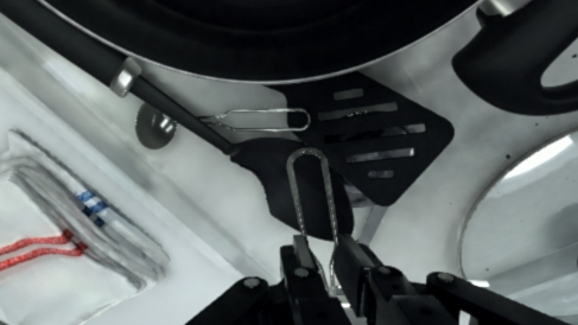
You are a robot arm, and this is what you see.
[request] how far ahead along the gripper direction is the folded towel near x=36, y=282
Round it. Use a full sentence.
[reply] The folded towel near x=36, y=282 lies ahead of the gripper tips, along the gripper axis, by 6 inches.
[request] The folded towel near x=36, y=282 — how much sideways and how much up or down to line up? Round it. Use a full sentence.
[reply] To face the folded towel near x=36, y=282 head-on, the hand should translate 9 inches left and 4 inches down.
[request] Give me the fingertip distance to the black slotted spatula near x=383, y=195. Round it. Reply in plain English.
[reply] Distance from the fingertips to the black slotted spatula near x=383, y=195: 5 inches.
